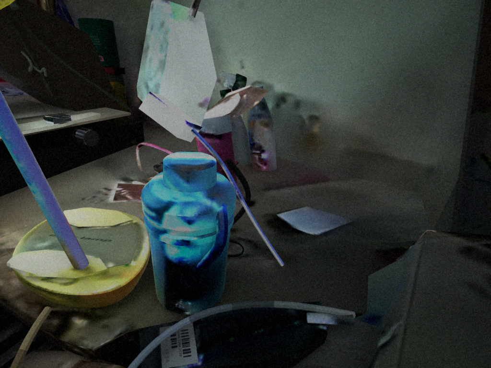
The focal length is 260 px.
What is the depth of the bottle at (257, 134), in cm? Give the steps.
True span ≈ 5.8 cm
Edges: (248, 135), (274, 133)
Apparent span = √((274 - 248)² + (135 - 133)²) = 26 px
Distance from the camera = focal length · true span / apparent span = 260 · 5.8 / 26 = 58.0 cm
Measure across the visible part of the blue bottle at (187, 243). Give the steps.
True span ≈ 7.3 cm
Edges: (150, 243), (229, 243)
Apparent span = 229 - 150 = 79 px
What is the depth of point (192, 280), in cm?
24.6
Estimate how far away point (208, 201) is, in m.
0.217
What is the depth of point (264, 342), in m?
0.223
